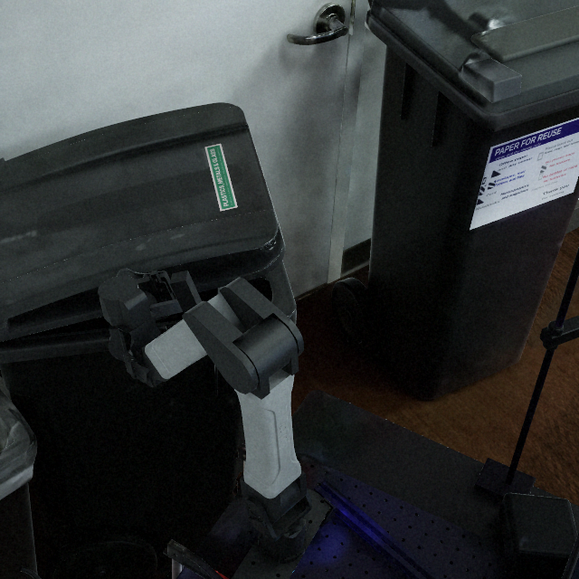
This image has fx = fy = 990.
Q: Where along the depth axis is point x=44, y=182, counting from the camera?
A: 1.83 m, roughly.
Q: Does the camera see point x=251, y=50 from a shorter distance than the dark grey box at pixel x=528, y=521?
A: Nope.
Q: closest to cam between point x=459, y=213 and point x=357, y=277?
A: Point x=459, y=213 is closest.
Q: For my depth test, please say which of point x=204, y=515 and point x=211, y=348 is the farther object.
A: It's point x=204, y=515.
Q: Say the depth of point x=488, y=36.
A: I'd say 2.03 m.
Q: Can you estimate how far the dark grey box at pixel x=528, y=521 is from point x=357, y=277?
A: About 1.64 m.
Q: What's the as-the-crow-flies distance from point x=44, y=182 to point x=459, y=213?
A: Around 0.91 m, point to point.
